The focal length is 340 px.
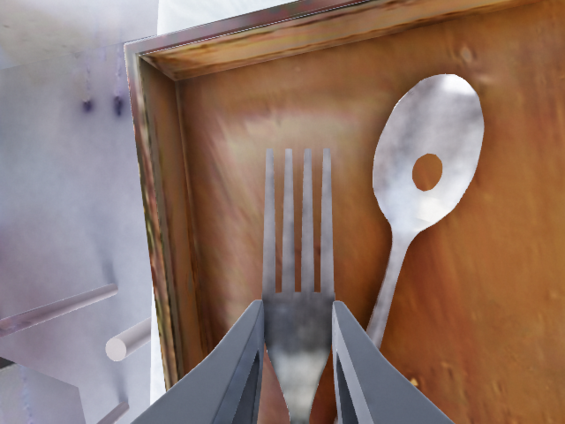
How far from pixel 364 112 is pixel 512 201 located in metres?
0.064

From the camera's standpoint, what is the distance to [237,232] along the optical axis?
145mm

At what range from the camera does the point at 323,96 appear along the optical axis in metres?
0.137

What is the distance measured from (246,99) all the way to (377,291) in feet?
0.317

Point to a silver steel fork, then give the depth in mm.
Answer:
[285,315], 111 mm

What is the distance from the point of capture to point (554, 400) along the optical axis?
122mm

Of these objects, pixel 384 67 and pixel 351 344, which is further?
pixel 384 67

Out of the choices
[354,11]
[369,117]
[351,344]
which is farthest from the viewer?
[369,117]

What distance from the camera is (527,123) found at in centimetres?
12.2

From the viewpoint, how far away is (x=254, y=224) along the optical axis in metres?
0.144

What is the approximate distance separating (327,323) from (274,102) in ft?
0.295

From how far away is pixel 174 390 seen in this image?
6.3 centimetres

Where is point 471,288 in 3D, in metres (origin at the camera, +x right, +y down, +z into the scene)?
(0.072, 0.029, 0.127)

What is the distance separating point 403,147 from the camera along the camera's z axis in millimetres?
128

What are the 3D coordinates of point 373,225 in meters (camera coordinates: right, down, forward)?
(0.036, 0.005, 0.134)

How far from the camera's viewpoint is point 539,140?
0.122 meters

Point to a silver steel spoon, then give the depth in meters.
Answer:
[439, 105], 0.123 meters

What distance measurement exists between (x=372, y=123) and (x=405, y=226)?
0.140 feet

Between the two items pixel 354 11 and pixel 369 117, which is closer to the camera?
pixel 354 11
